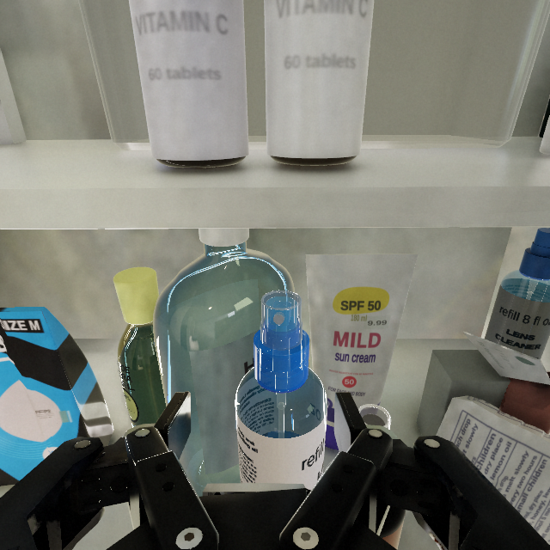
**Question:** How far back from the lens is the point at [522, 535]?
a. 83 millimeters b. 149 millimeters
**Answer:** a

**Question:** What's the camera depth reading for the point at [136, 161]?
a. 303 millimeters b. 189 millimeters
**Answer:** b

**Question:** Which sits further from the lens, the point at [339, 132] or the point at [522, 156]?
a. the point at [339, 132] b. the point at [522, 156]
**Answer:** b

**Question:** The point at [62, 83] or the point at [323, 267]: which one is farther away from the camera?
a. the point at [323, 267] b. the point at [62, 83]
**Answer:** b

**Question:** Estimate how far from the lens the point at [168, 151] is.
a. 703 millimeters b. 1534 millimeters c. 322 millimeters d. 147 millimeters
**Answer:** d

